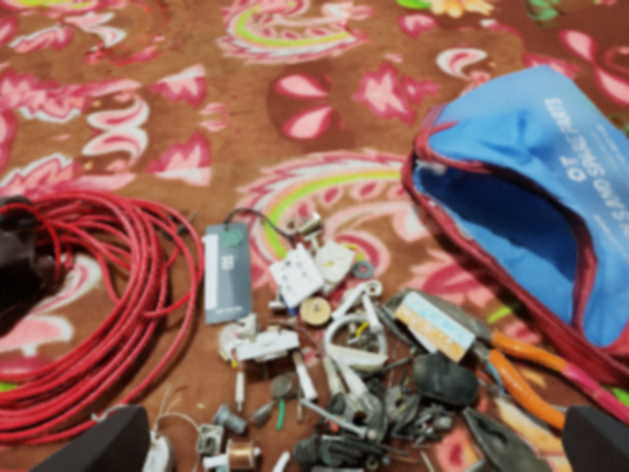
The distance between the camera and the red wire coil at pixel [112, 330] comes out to 37 centimeters.
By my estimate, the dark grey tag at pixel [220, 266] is 42 centimeters from the camera.
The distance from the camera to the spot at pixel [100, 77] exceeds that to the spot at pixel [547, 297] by 21 centimeters.
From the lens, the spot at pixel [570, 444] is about 8 centimeters away.
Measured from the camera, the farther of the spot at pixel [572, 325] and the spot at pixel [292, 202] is the spot at pixel [292, 202].
